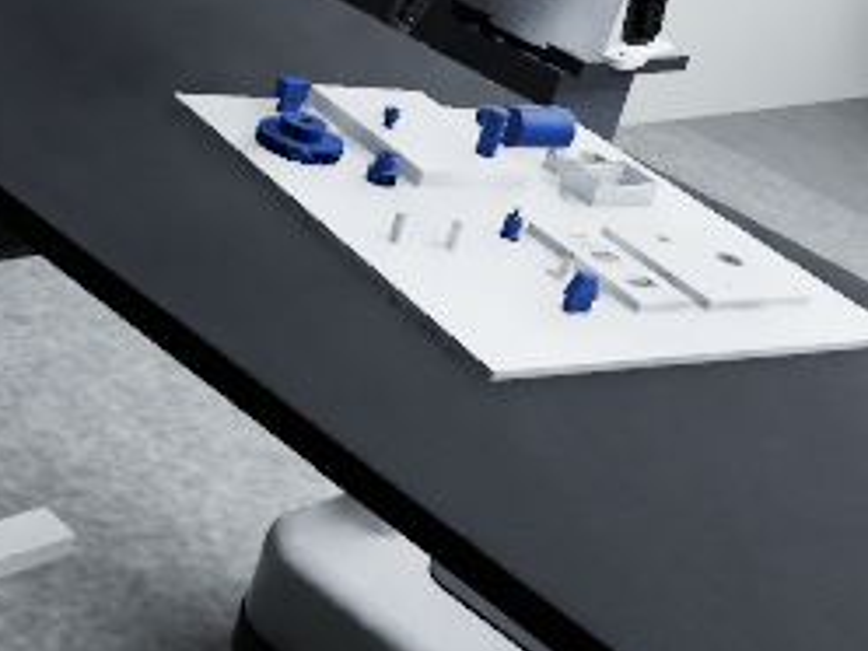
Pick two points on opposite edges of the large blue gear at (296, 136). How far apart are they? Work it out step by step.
Actual size: about 6.2 cm
Endpoints: (255, 126), (342, 147)
Apparent size = sqrt((342 - 255)^2 + (147 - 126)^2) = 89 px
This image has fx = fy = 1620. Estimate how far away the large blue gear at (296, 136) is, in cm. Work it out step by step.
Depth = focal length * actual size / apparent size = 1620 * 6.2 / 89 = 112.9 cm
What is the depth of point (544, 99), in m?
1.58
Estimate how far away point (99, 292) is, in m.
0.90
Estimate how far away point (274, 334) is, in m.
0.87
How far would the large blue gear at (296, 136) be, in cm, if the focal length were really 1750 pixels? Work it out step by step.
Depth = focal length * actual size / apparent size = 1750 * 6.2 / 89 = 121.9 cm
